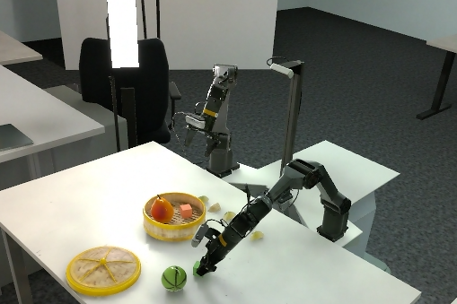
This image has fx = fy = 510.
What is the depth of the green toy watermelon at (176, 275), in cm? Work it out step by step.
Physical span ≈ 7.3 cm
Edges: (165, 287), (183, 269)
Span in pixels = √((183 - 165)² + (287 - 269)²) = 25 px
Distance from the camera = focal length × physical span / span in pixels = 510 × 7.3 / 25 = 148.9 cm
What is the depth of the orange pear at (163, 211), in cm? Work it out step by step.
Physical span ≈ 8.1 cm
Edges: (151, 205), (173, 216)
Span in pixels = √((173 - 151)² + (216 - 205)²) = 25 px
Distance from the camera = focal length × physical span / span in pixels = 510 × 8.1 / 25 = 165.2 cm
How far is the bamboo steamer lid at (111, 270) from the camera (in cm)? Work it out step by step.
Physical span ≈ 21.7 cm
Edges: (66, 275), (140, 267)
Span in pixels = √((140 - 66)² + (275 - 267)²) = 74 px
Distance from the camera = focal length × physical span / span in pixels = 510 × 21.7 / 74 = 149.6 cm
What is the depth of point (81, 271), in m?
1.529
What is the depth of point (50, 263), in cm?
158.4
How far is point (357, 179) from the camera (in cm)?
226.4
